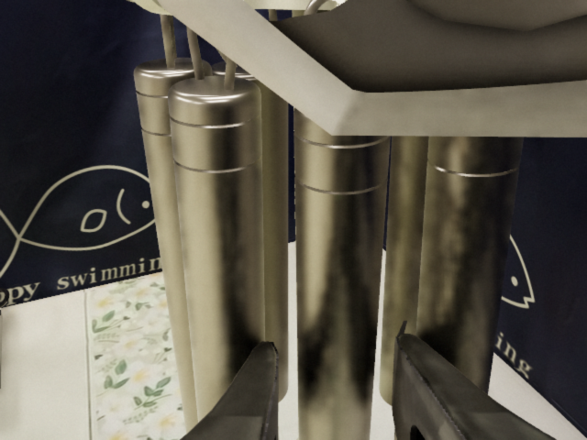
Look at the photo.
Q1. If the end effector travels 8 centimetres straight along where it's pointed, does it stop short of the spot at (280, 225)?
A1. nope

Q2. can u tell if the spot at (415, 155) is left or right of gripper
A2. right

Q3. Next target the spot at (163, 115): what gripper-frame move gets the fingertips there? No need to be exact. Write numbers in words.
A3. left: three centimetres, up: five centimetres and forward: one centimetre

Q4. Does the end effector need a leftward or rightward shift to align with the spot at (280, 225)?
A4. left

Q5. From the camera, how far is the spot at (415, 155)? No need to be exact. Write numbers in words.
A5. thirteen centimetres

